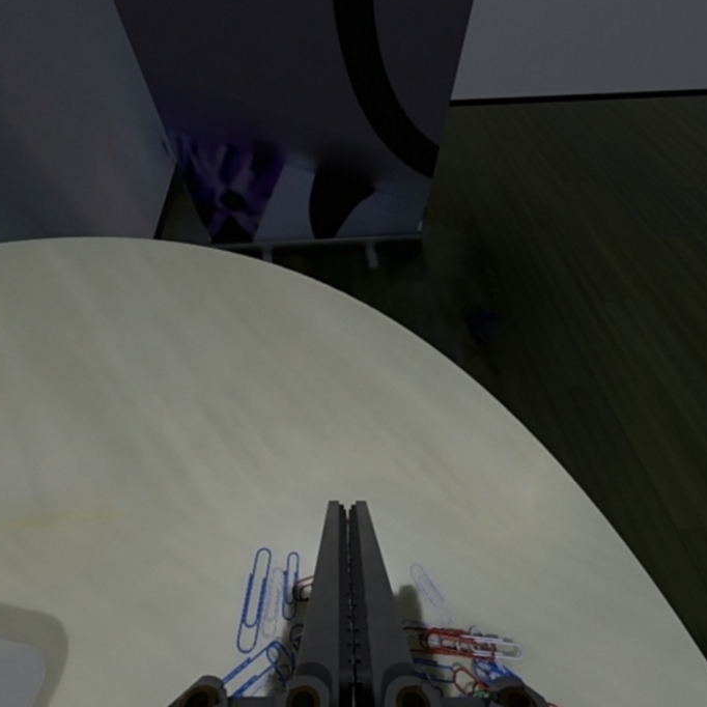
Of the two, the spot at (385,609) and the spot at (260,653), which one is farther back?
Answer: The spot at (260,653).
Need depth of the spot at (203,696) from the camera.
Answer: ~36 mm.
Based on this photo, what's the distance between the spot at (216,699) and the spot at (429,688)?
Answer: ~39 mm.
